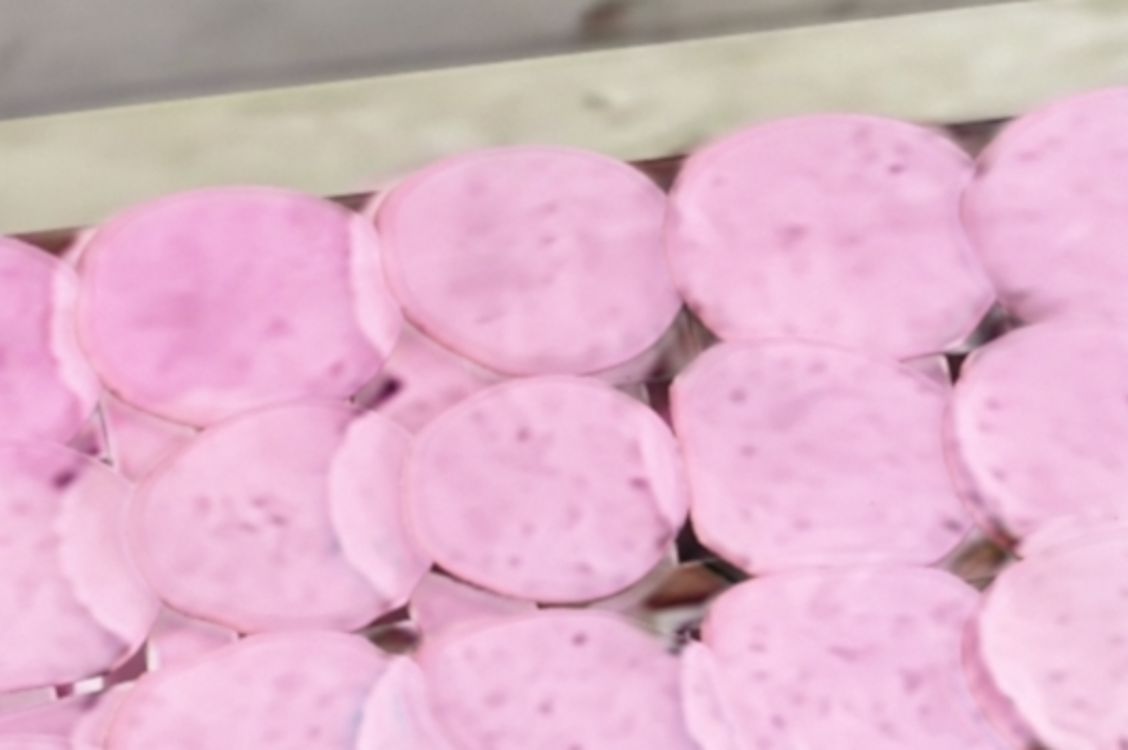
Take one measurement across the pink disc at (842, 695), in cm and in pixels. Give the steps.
Actual size: about 5.4 cm
Edge pixels: (740, 724), (961, 663)
Apparent size = sqrt((961 - 740)^2 + (724 - 663)^2) = 229 px
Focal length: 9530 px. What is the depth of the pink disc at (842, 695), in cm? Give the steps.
Distance = focal length * actual size / apparent size = 9530 * 5.4 / 229 = 224.7 cm
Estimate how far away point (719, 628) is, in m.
2.192
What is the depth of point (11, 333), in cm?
225.1
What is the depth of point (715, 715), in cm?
217.1
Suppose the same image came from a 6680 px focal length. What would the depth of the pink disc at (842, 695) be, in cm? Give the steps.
Distance = focal length * actual size / apparent size = 6680 * 5.4 / 229 = 157.5 cm
